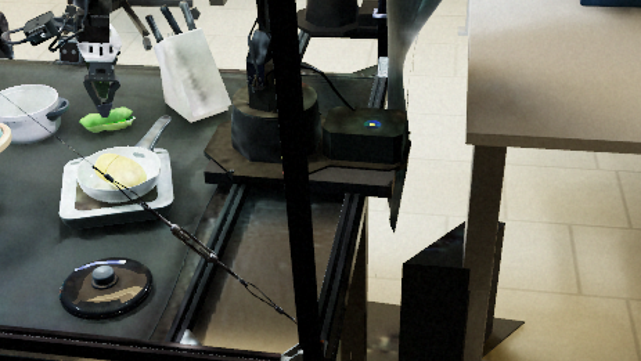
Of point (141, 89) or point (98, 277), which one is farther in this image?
point (141, 89)

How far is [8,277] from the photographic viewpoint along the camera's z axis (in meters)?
1.056

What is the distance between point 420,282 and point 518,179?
982mm

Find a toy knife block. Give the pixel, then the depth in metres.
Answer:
(201,86), 1.377 metres

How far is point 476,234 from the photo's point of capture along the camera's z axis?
1.669m

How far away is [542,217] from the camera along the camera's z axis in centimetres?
244.7

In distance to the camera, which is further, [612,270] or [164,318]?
[612,270]

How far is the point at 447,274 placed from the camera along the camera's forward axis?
1.734 m

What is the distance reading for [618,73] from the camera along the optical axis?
1.591 m

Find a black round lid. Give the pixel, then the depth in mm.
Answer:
[121, 293], 1001 mm

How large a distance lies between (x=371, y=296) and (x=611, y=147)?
36.22 inches

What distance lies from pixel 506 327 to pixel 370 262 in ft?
1.381

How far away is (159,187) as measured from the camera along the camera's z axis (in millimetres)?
1165

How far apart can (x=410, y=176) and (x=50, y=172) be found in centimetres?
154.8

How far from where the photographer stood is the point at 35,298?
102.0cm

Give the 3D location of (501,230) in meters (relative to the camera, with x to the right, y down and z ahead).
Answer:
(0.397, 0.110, 1.844)

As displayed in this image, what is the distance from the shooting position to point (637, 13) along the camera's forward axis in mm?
1840

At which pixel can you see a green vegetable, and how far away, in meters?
(93, 123), 1.352 meters

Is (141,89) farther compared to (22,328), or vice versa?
(141,89)

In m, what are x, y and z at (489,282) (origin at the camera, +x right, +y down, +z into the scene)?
(0.348, 0.211, 1.729)
